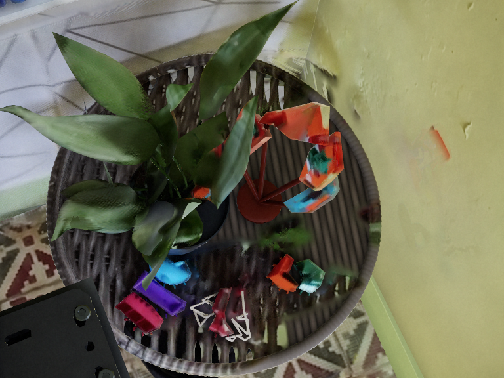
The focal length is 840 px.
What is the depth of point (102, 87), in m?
1.02
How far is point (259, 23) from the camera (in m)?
1.02
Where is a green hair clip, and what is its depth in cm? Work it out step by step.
Pixel: (308, 268)
Opposite edges: (308, 259), (312, 292)
Size in the image = sqrt((312 - 308)^2 + (292 - 259)^2) = 33 px
Actual size ≈ 5.1 cm
Distance = focal length * actual size / size in the image = 840 * 5.1 / 33 = 129.8 cm
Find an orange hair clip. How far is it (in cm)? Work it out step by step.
Pixel: (275, 275)
Opposite edges: (274, 264), (297, 285)
Size in the image = sqrt((297 - 274)^2 + (285 - 264)^2) = 31 px
Actual size ≈ 4.7 cm
Distance = focal length * actual size / size in the image = 840 * 4.7 / 31 = 127.4 cm
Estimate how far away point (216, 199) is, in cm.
108.1
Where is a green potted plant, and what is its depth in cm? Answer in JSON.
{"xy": [167, 227], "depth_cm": 100.9}
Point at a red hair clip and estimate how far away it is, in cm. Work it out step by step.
Pixel: (133, 311)
Opposite edges: (123, 297), (154, 330)
Size in the image = sqrt((154 - 123)^2 + (330 - 297)^2) = 45 px
Actual size ≈ 6.8 cm
Distance = focal length * actual size / size in the image = 840 * 6.8 / 45 = 126.9 cm
